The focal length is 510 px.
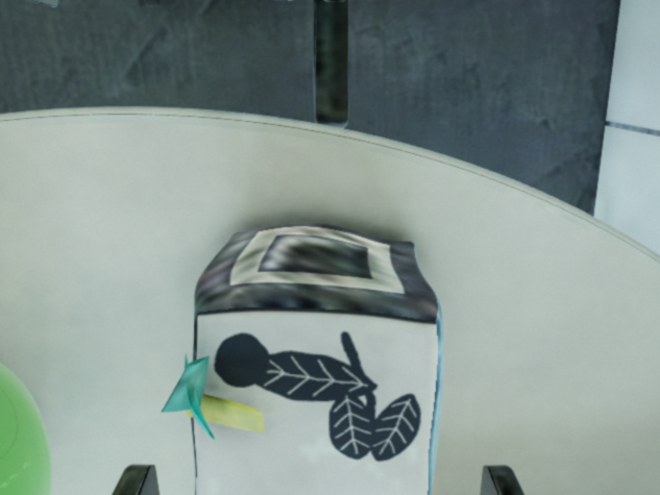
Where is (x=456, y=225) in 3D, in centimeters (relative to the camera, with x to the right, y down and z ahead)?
(5.6, -1.0, 22.6)

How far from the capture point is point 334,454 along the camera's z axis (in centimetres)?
16.5

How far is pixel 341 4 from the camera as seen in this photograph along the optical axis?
0.836 feet

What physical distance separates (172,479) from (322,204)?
0.170 meters

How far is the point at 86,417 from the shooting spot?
257 millimetres

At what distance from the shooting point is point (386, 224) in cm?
22.5

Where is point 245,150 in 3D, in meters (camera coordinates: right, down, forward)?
(-0.036, -0.041, 0.213)

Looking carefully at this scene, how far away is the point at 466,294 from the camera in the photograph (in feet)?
0.781

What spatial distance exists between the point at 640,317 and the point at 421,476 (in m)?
0.147

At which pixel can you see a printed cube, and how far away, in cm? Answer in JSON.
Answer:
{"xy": [322, 348], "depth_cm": 15.4}

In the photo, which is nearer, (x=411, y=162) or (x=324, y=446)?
(x=324, y=446)

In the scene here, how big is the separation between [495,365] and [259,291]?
0.147 metres

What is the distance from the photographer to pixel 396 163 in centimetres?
21.6

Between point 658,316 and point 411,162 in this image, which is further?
point 658,316

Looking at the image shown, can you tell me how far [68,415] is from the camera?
0.256 meters

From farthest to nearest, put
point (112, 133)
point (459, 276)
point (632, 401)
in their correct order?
point (632, 401)
point (459, 276)
point (112, 133)

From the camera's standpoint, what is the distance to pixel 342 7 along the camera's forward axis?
255mm

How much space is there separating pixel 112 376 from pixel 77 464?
0.058 m
